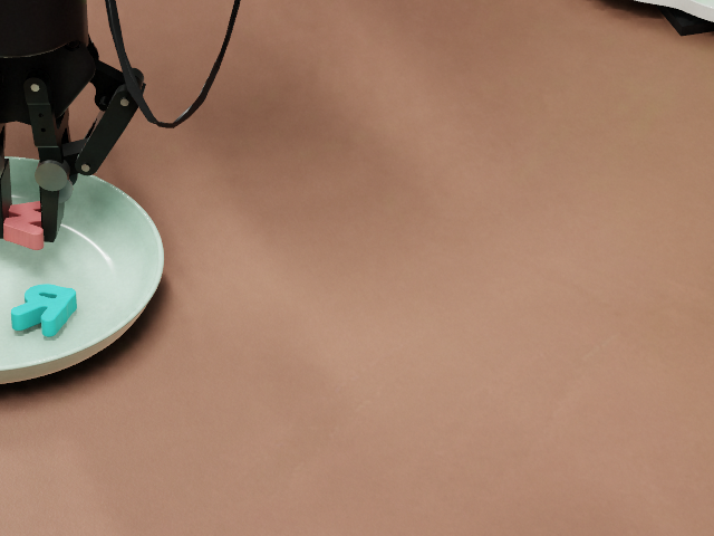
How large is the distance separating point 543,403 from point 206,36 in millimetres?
406

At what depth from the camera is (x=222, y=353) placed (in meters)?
1.431

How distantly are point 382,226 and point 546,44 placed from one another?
231mm

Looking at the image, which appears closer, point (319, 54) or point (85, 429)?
point (85, 429)

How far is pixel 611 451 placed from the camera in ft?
4.519

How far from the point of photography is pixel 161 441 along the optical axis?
4.496 feet

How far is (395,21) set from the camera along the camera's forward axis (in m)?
1.717

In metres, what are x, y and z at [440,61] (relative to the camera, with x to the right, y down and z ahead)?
(0.052, -0.128, 1.679)

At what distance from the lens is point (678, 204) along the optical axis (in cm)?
156.1

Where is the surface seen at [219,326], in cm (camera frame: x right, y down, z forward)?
(-7.4, 3.1, 145.0)

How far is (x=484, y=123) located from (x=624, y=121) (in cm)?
8.5

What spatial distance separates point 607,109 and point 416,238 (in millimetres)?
184

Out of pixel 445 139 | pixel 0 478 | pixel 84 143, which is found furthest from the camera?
pixel 445 139

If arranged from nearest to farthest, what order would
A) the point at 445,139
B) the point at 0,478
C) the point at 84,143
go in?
the point at 0,478
the point at 84,143
the point at 445,139

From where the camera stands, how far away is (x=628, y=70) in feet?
5.508

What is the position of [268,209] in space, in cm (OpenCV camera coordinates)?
(-5.1, -3.3, 154.2)

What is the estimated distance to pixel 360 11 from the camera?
172.5 cm

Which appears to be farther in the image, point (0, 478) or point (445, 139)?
point (445, 139)

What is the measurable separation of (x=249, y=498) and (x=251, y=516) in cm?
1.3

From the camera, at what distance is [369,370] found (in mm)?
1424

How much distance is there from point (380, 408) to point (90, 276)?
186 mm

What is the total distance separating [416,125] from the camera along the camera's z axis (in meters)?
1.619

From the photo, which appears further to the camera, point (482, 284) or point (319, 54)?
point (319, 54)
